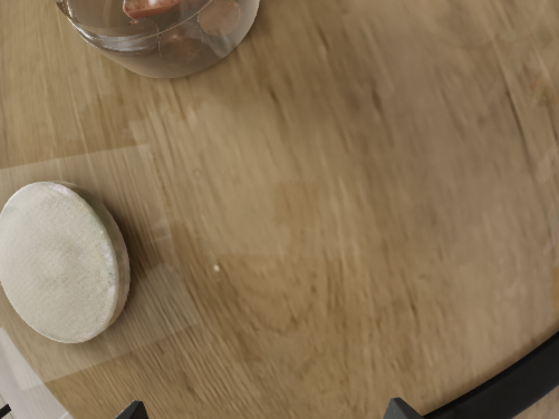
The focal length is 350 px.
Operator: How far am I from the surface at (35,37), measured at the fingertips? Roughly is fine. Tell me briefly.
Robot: Estimated at 0.23 meters.
